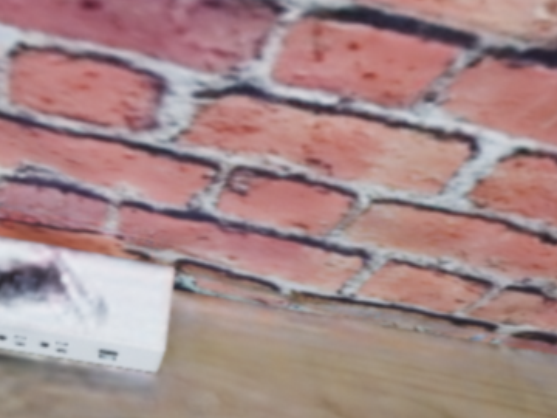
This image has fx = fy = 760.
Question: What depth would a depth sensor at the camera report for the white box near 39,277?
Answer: 52.7cm

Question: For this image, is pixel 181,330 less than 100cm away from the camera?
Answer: yes

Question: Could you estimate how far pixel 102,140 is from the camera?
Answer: 48.4cm

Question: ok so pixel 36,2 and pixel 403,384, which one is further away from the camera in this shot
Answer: pixel 403,384

